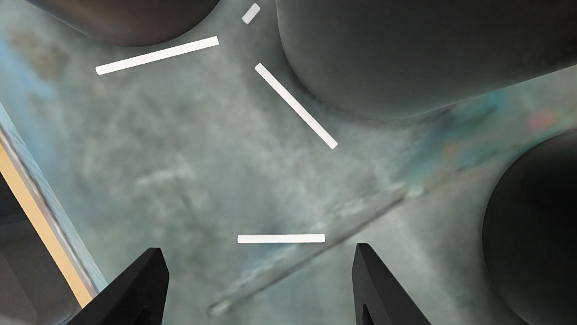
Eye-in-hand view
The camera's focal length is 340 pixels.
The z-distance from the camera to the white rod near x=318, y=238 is 152 millimeters.
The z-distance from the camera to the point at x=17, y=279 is 629 millimeters.
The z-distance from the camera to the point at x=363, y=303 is 86 millimeters.
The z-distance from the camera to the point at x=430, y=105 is 106 millimeters.
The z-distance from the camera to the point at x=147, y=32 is 141 millimeters.
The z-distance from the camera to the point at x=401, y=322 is 63 millimeters.
